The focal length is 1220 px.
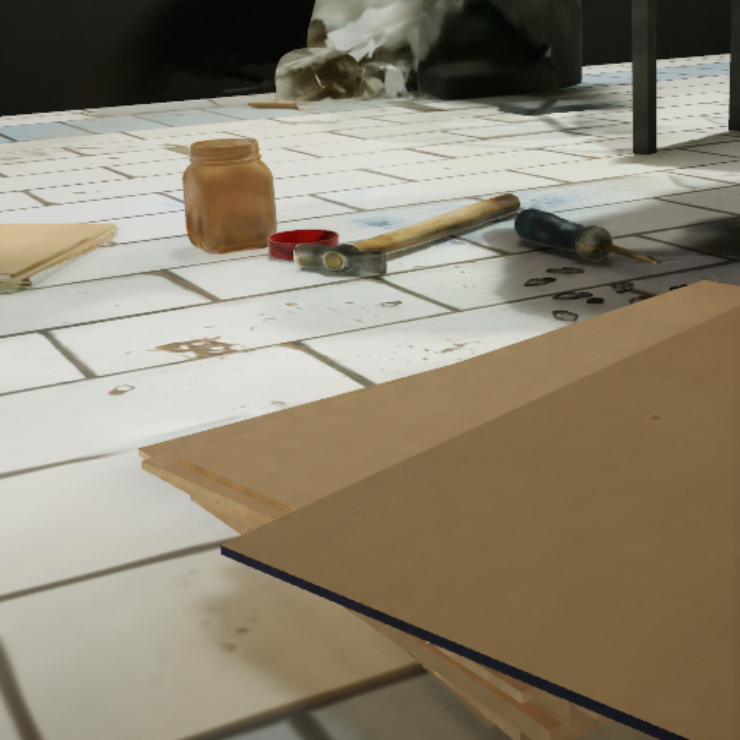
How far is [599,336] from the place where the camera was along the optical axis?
21.50 inches

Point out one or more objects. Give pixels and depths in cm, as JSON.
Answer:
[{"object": "dark blue screwdriver", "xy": [561, 233], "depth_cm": 102.2}, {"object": "hammer", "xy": [376, 262], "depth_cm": 97.7}, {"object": "orange-brown jar", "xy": [218, 184], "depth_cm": 106.3}, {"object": "dark stool", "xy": [643, 54], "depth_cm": 151.8}]

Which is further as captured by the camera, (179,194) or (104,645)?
(179,194)

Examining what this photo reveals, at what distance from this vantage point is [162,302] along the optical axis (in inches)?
36.70

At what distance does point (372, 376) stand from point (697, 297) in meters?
0.213

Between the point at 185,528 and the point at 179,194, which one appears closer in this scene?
the point at 185,528

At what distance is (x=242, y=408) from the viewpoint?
693mm

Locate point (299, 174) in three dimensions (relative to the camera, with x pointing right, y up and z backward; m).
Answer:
(-0.087, 0.244, -1.525)

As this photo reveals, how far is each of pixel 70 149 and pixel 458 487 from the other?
159.7 centimetres

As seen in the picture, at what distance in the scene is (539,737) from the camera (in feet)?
1.080

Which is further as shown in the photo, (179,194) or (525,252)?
(179,194)

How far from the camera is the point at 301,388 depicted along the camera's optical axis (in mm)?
723

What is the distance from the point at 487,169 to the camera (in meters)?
1.496

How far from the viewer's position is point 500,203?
46.49 inches

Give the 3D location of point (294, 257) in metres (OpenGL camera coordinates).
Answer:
(-0.063, 0.093, -1.018)

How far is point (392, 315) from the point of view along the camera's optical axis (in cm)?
86.8

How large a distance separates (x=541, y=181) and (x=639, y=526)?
108.3 cm

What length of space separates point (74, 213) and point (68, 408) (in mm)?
665
